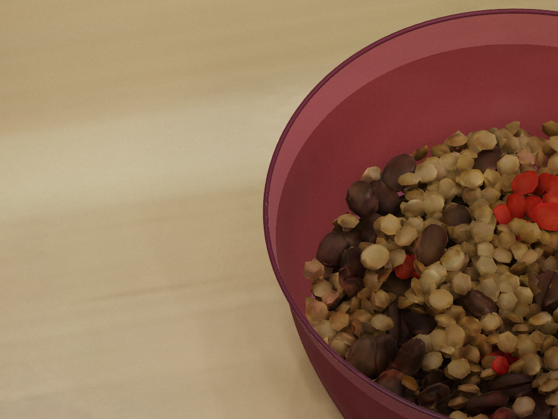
[INFO] estimated depth of point column 21, row 373: 645 millimetres
[INFO] estimated depth of point column 449, row 186: 655 millimetres
[INFO] estimated depth of point column 213, row 356: 648 millimetres
[INFO] estimated depth of point column 95, row 338: 651 millimetres
[INFO] estimated depth of point column 99, row 387: 642 millimetres
